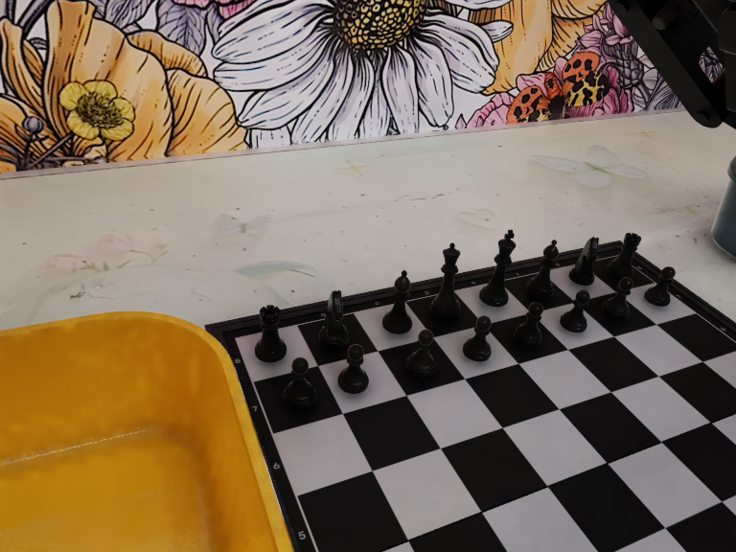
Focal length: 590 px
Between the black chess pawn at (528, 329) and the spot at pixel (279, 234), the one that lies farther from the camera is the spot at pixel (279, 234).
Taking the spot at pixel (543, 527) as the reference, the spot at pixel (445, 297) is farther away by 10 cm.
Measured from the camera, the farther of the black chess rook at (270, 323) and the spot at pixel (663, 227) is the spot at pixel (663, 227).
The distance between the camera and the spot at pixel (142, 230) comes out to 44 cm.
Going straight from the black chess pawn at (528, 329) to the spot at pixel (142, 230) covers 29 cm.
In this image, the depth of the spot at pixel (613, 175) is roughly 59 cm.
